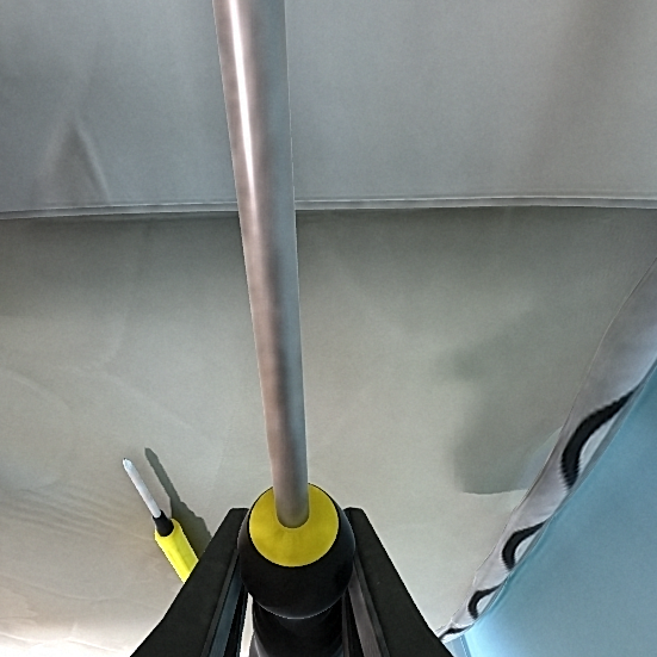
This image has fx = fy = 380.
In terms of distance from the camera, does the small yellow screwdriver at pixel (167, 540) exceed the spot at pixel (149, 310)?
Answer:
Yes.
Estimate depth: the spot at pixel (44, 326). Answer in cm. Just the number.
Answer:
14
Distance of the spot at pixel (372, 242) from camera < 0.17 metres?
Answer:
Yes.
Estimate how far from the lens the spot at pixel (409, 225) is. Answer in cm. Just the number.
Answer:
12
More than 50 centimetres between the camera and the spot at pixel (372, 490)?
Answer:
No.
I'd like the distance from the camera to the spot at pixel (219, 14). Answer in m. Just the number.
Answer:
0.03
